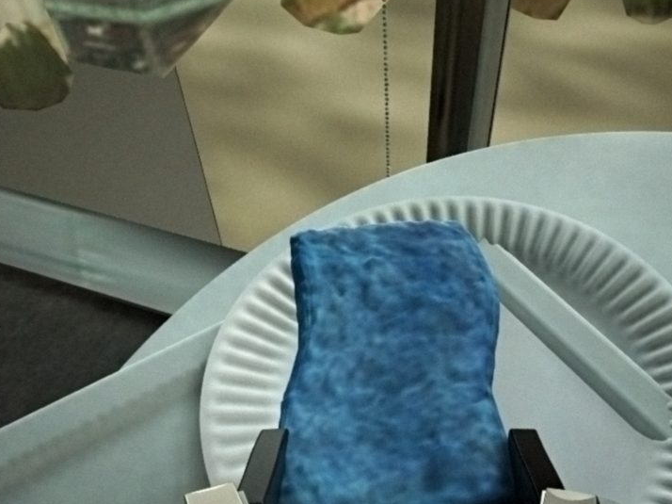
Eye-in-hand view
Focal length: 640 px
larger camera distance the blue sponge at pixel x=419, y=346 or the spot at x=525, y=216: The spot at x=525, y=216.
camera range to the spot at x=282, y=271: 31.3 cm.
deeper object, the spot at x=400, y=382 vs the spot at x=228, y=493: The spot at x=400, y=382.
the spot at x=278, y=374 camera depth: 27.8 cm.
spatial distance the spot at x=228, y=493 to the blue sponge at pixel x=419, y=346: 8.4 cm.
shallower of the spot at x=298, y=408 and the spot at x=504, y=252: The spot at x=298, y=408.
